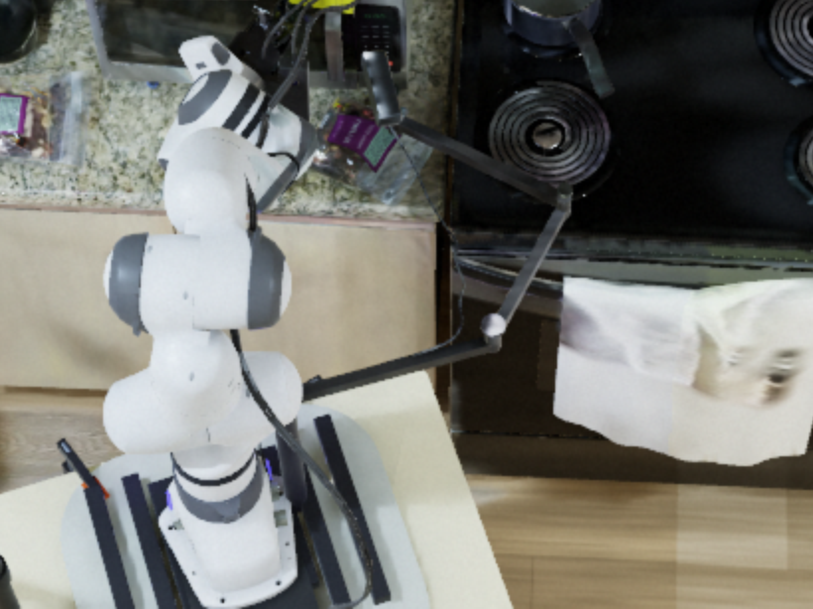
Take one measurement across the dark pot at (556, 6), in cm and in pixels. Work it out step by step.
True size ≈ 13.7 cm
Edges: (507, 21), (598, 13)
Size in the image = sqrt((598 - 507)^2 + (21 - 13)^2) = 91 px
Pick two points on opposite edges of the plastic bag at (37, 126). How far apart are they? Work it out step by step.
True size ≈ 13.7 cm
Edges: (37, 73), (37, 160)
Size in the image = 160 - 73 = 87 px
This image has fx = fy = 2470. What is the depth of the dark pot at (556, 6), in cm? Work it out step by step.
Depth = focal length * true size / size in the image = 2470 * 13.7 / 91 = 371.9 cm
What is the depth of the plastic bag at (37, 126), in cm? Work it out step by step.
Depth = focal length * true size / size in the image = 2470 * 13.7 / 87 = 389.0 cm
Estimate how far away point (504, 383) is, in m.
3.977
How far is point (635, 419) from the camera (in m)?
3.846
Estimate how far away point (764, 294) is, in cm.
354.8
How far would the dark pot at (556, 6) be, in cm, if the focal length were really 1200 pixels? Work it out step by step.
Depth = focal length * true size / size in the image = 1200 * 13.7 / 91 = 180.7 cm
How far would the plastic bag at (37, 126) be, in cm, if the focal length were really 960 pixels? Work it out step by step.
Depth = focal length * true size / size in the image = 960 * 13.7 / 87 = 151.2 cm
